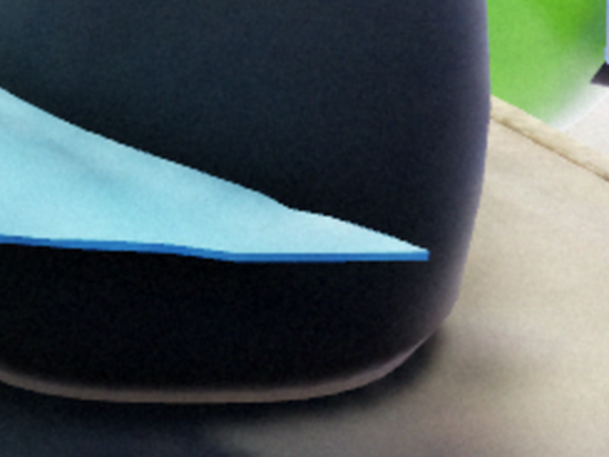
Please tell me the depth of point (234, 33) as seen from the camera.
Around 33.4 cm
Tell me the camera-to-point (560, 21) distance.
Around 51.1 cm
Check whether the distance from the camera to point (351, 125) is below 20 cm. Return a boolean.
False
